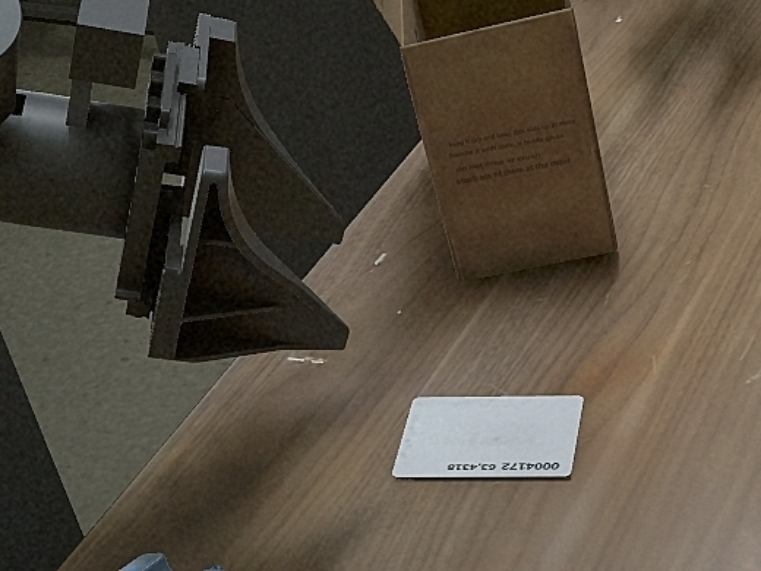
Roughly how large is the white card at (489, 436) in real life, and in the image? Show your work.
Physical size ≈ 8.6 cm
Edges: (402, 437), (577, 436)
Size in pixels = √((577 − 402)² + (437 − 436)²) = 175 px
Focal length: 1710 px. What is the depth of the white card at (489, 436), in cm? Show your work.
Depth = focal length × physical size / size in pixels = 1710 × 8.6 / 175 = 84.0 cm
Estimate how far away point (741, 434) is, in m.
0.808
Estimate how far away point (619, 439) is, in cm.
81.3
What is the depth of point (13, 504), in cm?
108.3
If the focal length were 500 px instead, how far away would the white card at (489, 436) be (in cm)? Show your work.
Depth = focal length × physical size / size in pixels = 500 × 8.6 / 175 = 24.6 cm
